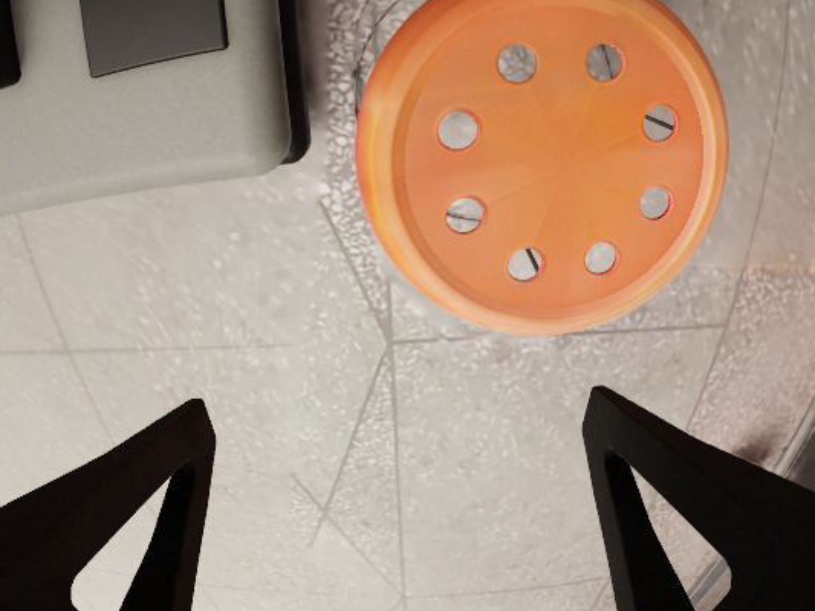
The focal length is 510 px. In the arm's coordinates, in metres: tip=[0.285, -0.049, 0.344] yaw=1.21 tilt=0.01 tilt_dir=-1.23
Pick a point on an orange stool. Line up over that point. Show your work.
Orange stool: pixel (586, 159)
Going straight down, the gripper lands at: (395, 154)
Offset right in the image: about 0.133 m
Offset up in the image: about -0.004 m
Image right, in the arm's axes = (cos(yaw), sin(yaw)) = (cos(1.21), sin(1.21)) = (0.353, 0.936)
Image up, in the arm's axes = (-sin(yaw), cos(yaw)) = (-0.936, 0.353)
Move = offset right * image right + offset up * image up = 0.133 * (0.353, 0.936) + (-0.004) * (-0.936, 0.353) = (0.051, 0.123) m
Goal = tip + move = (0.285, -0.049) + (0.051, 0.123) = (0.336, 0.074) m
Distance to move = sqrt(0.051^2 + 0.123^2) = 0.133 m
Already lined up (within 0.02 m)? 0.133 >= 0.02, so no
